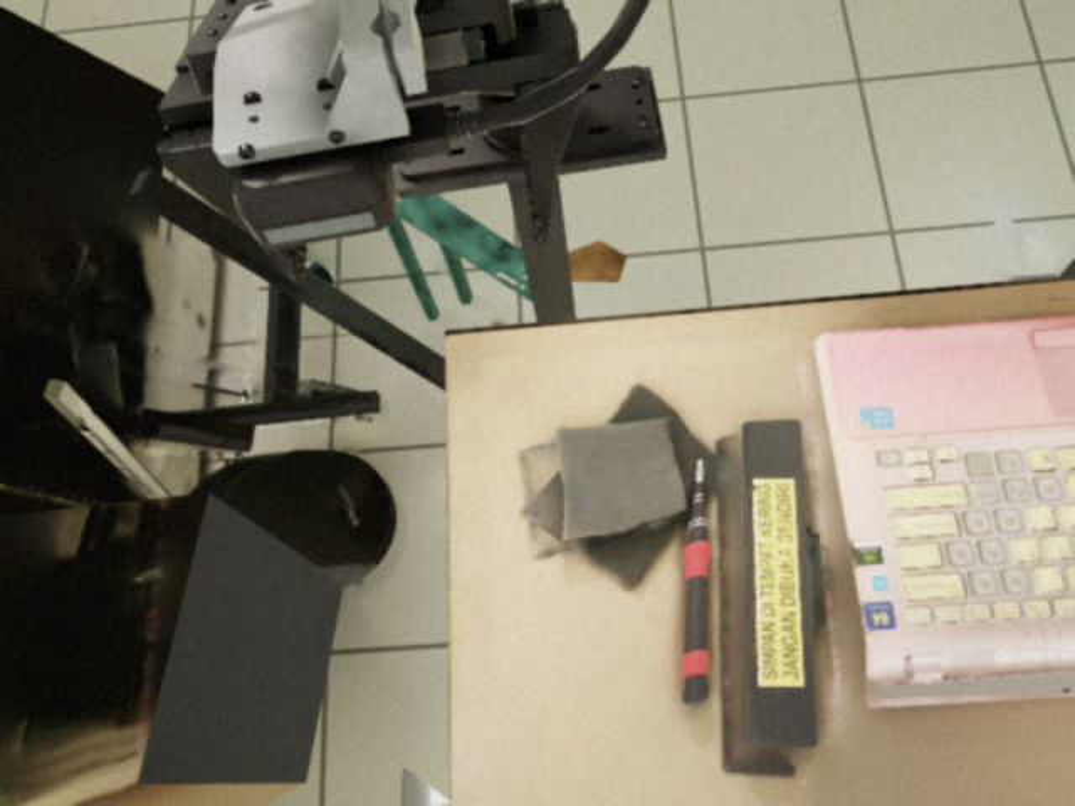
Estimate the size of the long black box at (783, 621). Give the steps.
Actual size ≈ 20.4 cm
Edge pixels: (782, 420), (784, 747)
Size in the image = √((784 - 782)² + (747 - 420)²) = 327 px
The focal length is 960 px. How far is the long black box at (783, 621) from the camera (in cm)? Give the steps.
Depth = focal length · actual size / size in the image = 960 · 20.4 / 327 = 59.9 cm
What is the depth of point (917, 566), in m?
0.59
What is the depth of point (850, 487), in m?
0.62
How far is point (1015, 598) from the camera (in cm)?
58.0
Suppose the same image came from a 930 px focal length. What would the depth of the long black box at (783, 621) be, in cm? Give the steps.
Depth = focal length · actual size / size in the image = 930 · 20.4 / 327 = 58.0 cm
